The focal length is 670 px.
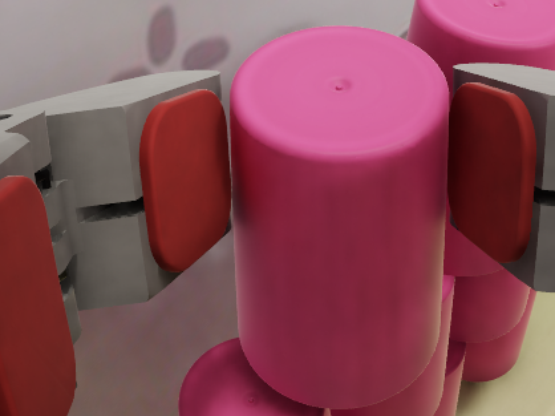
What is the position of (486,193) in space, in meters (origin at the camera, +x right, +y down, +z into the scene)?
(0.038, -0.003, 0.117)

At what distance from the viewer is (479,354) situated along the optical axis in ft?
1.126

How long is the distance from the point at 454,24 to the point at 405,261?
6.3cm

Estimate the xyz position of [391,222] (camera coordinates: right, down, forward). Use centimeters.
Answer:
(2.2, 0.3, 12.7)

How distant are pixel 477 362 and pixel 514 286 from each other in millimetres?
102

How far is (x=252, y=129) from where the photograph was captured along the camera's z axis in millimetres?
121

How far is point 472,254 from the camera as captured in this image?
0.660 feet

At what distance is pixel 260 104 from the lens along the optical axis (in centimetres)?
12.6

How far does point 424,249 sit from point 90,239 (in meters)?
0.070

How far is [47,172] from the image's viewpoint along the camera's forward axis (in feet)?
0.327

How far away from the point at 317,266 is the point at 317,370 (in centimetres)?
3.8

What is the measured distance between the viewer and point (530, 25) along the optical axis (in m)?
0.157

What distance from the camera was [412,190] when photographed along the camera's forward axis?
12.4 centimetres

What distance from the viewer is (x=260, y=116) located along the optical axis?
0.124 m

